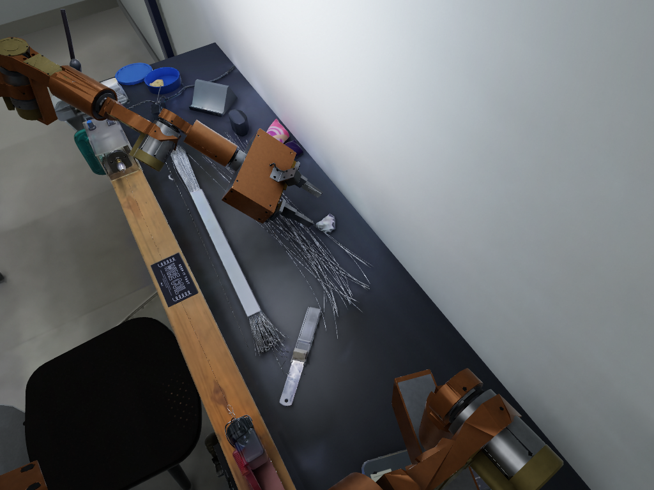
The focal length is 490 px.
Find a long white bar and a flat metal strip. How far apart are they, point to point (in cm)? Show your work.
Long white bar: at (216, 233), depth ≈ 93.0 cm
Flat metal strip: at (308, 330), depth ≈ 80.5 cm
Offset across the image ≈ 24.4 cm
Depth offset = 93.0 - 80.5 = 12.5 cm
Distance = √(offset across the image² + depth offset²) = √(24.4² + 12.5²) = 27.4 cm
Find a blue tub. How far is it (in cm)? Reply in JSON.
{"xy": [170, 76], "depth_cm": 129.9}
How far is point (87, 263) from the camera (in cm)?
196.8
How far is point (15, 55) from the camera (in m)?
0.846
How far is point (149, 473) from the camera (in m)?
1.029
